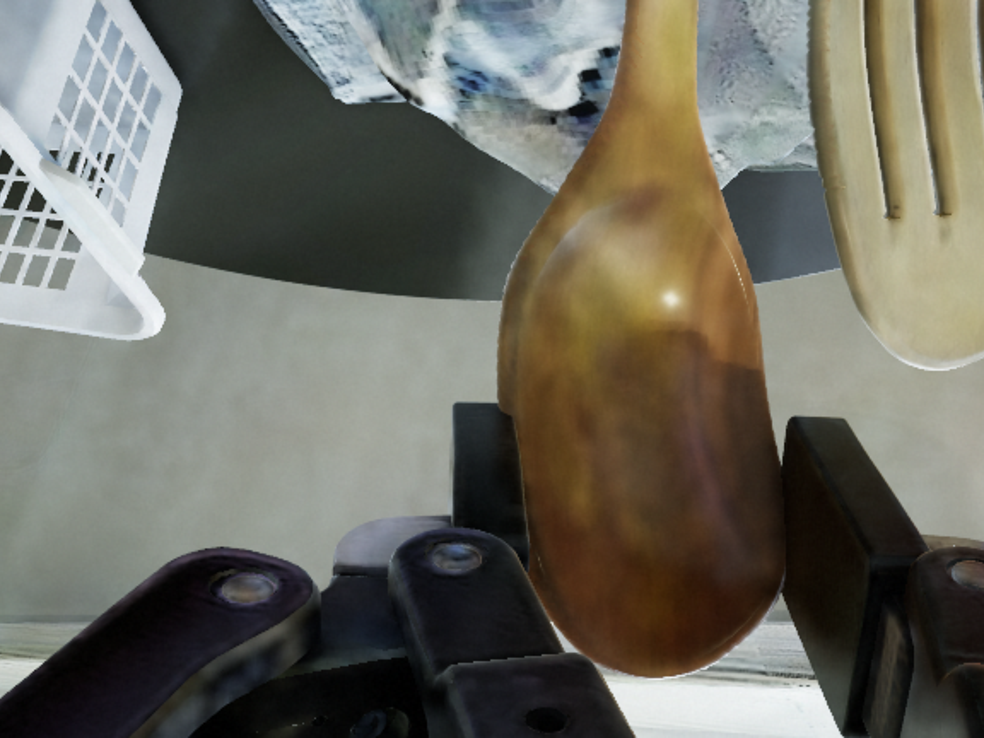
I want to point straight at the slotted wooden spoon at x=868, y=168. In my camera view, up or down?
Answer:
It has to go up to point at the slotted wooden spoon at x=868, y=168.
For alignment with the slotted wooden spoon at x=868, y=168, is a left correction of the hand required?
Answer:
no
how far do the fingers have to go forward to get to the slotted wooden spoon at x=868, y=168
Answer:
Approx. 1.9 in.
